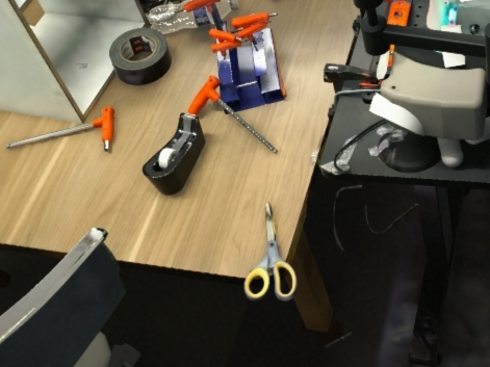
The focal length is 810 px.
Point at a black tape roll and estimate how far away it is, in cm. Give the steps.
Position in the image: (145, 68)
Opposite edges: (113, 65), (168, 47)
Apparent size = sqrt((168 - 113)^2 + (65 - 47)^2) = 58 px
Physical size: about 12.3 cm
Depth = focal length * physical size / apparent size = 810 * 12.3 / 58 = 171.8 cm
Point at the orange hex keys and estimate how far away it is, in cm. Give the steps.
Position in the image: (240, 23)
Opposite edges: (232, 25), (277, 14)
Apparent size = sqrt((277 - 232)^2 + (25 - 14)^2) = 46 px
Physical size: about 9.1 cm
Depth = focal length * physical size / apparent size = 810 * 9.1 / 46 = 160.2 cm
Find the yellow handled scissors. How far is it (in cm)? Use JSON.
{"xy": [273, 251], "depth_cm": 136.8}
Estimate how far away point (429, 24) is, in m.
1.428
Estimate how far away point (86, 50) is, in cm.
185.9
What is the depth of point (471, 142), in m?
1.237
